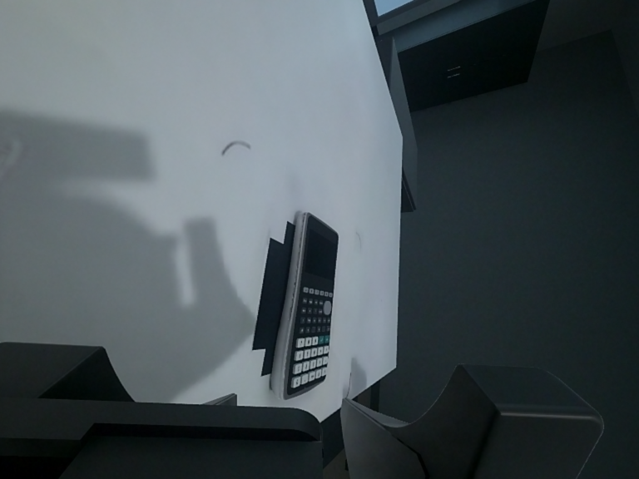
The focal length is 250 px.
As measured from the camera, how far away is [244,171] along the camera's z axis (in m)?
0.213

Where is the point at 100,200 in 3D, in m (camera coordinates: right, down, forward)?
(-0.112, -0.020, 0.125)

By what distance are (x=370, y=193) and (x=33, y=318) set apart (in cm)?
51.1

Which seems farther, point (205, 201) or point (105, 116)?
point (205, 201)

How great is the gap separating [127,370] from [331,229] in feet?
0.772

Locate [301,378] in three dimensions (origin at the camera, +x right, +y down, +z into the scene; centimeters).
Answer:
(-1.8, 13.7, 24.2)

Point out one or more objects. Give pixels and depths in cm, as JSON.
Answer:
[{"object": "calculator", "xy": [313, 289], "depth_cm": 26.9}]

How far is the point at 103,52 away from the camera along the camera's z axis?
0.421 ft

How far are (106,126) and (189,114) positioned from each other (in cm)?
5.4

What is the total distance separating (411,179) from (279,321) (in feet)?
4.767

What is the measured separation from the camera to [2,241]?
98mm

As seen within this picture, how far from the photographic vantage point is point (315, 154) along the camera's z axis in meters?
0.326

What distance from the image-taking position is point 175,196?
16.0cm

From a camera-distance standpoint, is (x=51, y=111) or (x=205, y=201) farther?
(x=205, y=201)

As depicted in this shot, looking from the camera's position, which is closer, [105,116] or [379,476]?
[379,476]

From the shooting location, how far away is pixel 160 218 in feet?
0.496

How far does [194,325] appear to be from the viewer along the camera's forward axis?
168 millimetres

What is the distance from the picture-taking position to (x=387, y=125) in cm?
69.9
